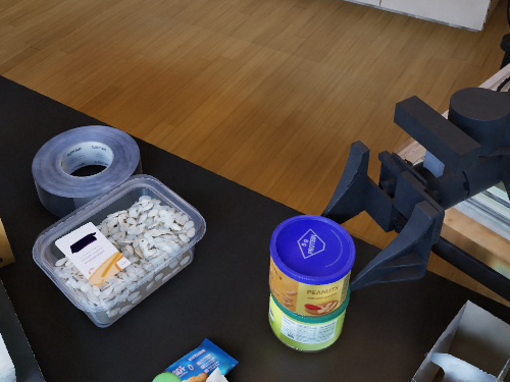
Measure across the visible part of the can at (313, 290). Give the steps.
True span ≈ 8.0 cm
Edges: (269, 282), (345, 296)
Span in the image = √((345 - 269)² + (296 - 282)²) = 77 px
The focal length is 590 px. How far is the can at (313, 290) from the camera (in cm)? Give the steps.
Distance = focal length · true span / span in the image = 590 · 8.0 / 77 = 61.3 cm
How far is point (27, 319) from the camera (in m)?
0.695
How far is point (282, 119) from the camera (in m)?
2.152
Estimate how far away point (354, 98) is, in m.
2.239
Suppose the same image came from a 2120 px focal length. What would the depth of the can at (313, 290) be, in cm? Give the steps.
Distance = focal length · true span / span in the image = 2120 · 8.0 / 77 = 220.3 cm
